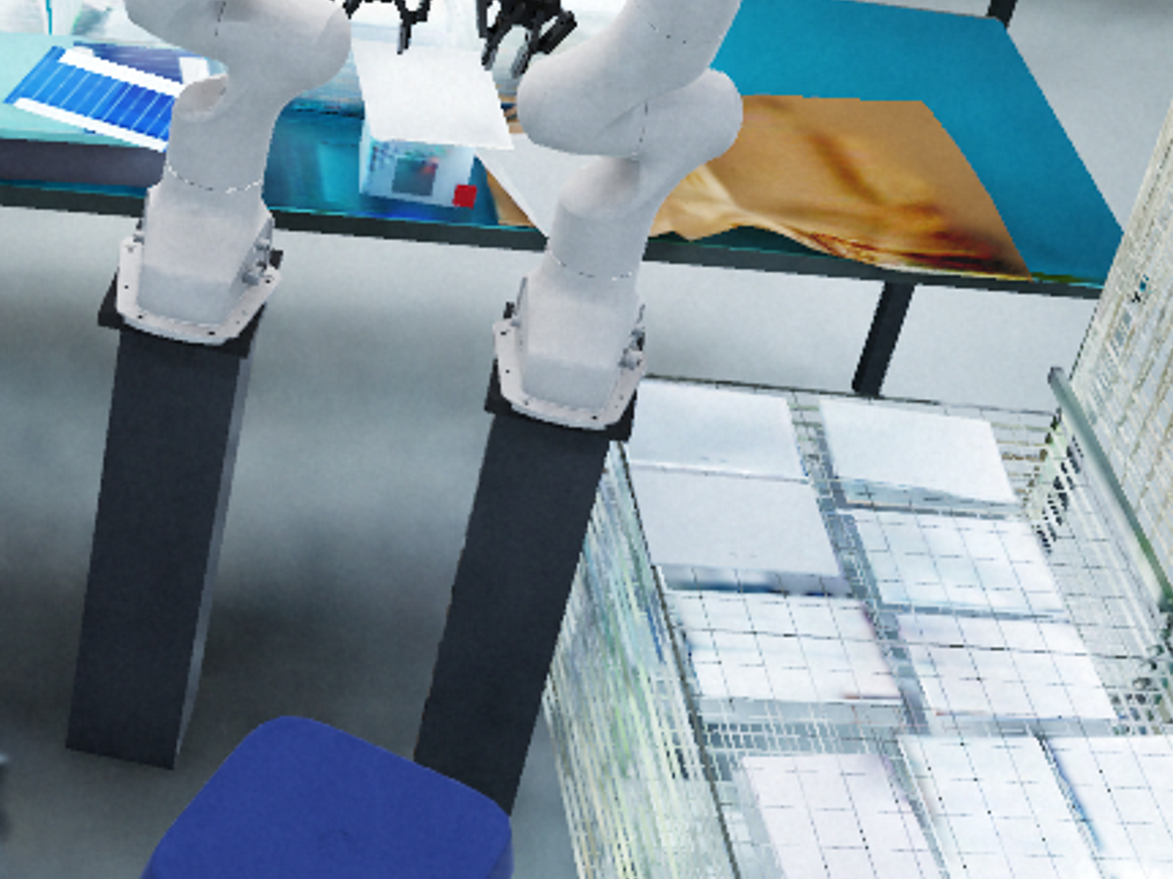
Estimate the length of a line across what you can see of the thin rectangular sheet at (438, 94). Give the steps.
Real span ≈ 17.0 cm
Opposite edges: (362, 88), (497, 100)
Span in pixels = √((497 − 362)² + (100 − 88)²) = 136 px
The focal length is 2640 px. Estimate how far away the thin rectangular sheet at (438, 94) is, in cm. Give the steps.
Depth = focal length × real span ÷ span in pixels = 2640 × 17.0 ÷ 136 = 330.0 cm
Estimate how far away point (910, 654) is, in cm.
314.8
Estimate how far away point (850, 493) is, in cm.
337.5
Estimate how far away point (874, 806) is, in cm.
291.2
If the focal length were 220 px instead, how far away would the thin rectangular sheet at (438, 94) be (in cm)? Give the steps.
Depth = focal length × real span ÷ span in pixels = 220 × 17.0 ÷ 136 = 27.5 cm
